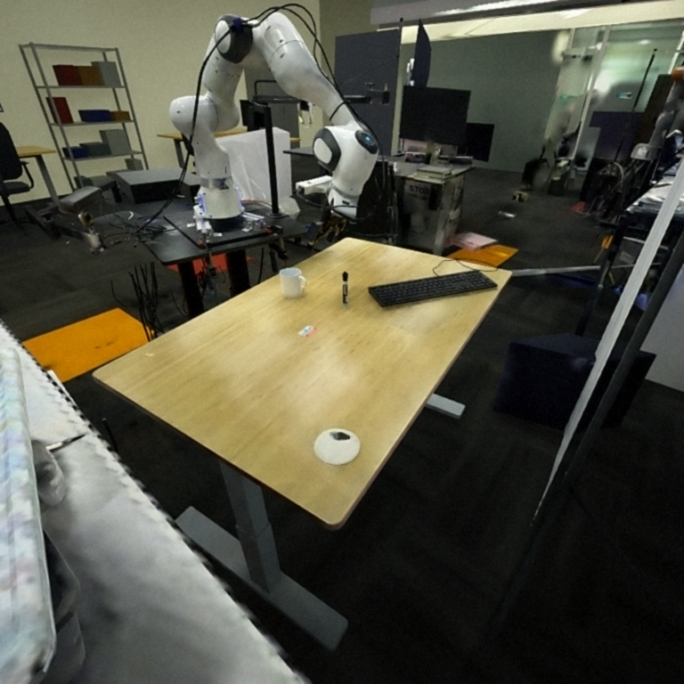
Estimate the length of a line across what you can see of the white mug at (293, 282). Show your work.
True size ≈ 10.5 cm
Opposite edges: (291, 268), (295, 297)
Apparent size = √((295 − 291)² + (297 − 268)²) = 29 px
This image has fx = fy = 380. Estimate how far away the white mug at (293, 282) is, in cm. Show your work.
Depth = focal length × true size ÷ apparent size = 380 × 10.5 ÷ 29 = 137.6 cm
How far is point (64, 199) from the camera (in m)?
0.911
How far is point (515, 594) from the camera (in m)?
1.129
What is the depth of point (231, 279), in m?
1.562
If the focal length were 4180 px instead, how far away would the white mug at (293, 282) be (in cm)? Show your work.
Depth = focal length × true size ÷ apparent size = 4180 × 10.5 ÷ 29 = 1513.4 cm
